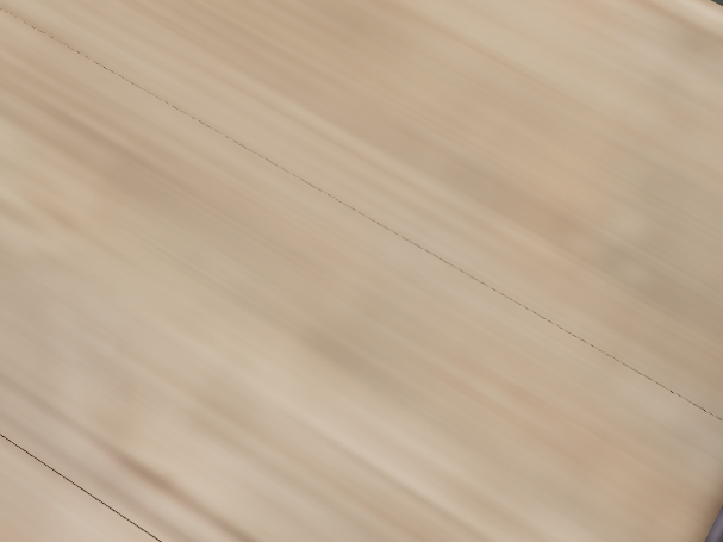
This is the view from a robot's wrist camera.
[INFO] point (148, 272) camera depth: 34.0 centimeters.
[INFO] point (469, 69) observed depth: 35.5 centimeters.
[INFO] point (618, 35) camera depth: 35.5 centimeters.
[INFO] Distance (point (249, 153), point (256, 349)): 8.2 centimeters.
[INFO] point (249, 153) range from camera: 35.1 centimeters.
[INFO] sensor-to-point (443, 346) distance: 32.7 centimeters.
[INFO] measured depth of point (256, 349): 33.0 centimeters.
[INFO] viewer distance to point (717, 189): 33.7 centimeters.
